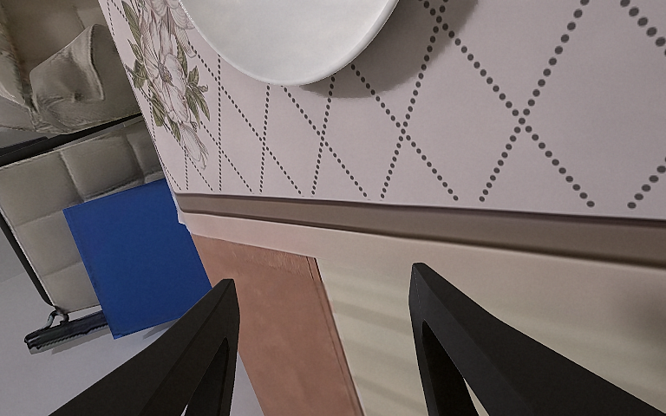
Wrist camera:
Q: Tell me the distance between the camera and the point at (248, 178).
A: approximately 38.5 centimetres
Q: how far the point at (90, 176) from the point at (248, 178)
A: approximately 74.1 centimetres
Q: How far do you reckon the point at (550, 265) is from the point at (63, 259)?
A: approximately 102.4 centimetres
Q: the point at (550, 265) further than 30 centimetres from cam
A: no
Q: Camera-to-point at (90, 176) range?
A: approximately 96.0 centimetres
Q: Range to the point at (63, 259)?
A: approximately 95.5 centimetres
